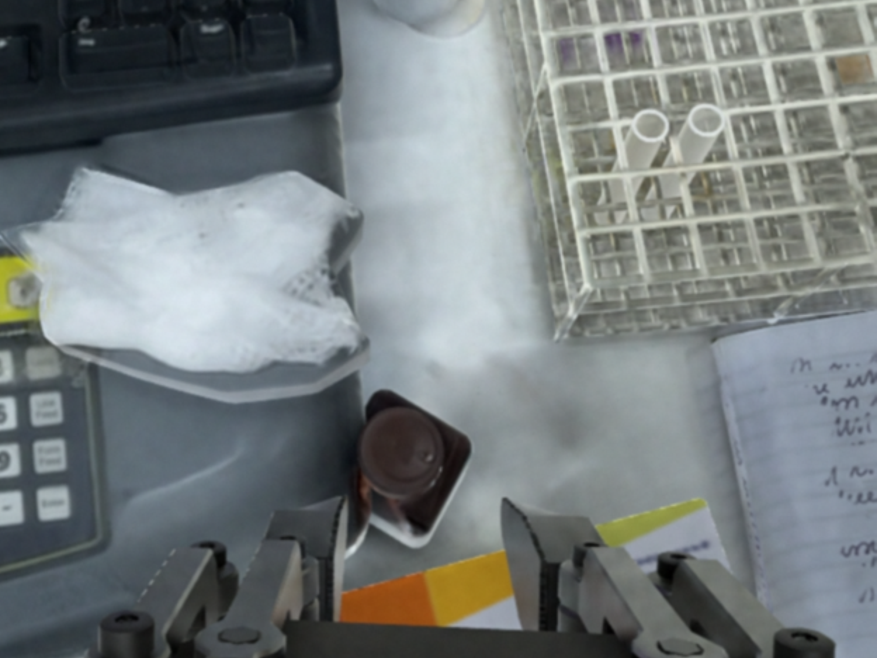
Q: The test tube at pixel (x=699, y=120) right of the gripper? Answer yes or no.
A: Yes
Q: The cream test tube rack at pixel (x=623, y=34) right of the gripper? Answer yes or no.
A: Yes
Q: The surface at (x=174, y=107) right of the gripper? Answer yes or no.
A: No
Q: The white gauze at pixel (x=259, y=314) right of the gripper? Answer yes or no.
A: No
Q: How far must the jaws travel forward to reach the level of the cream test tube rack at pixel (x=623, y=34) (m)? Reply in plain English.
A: Depth-wise, along the approach, the cream test tube rack at pixel (x=623, y=34) lies in front of the fingers by 0.177 m.
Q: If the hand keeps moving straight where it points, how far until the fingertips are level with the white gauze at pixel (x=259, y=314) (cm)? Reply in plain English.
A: Along the gripper's pointing direction, the white gauze at pixel (x=259, y=314) lies ahead of the fingertips by 5.8 cm.
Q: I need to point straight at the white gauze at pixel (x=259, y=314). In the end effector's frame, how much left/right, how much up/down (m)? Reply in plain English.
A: The alignment correction needed for the white gauze at pixel (x=259, y=314) in the end effector's frame is 0.045 m to the left and 0.038 m up.
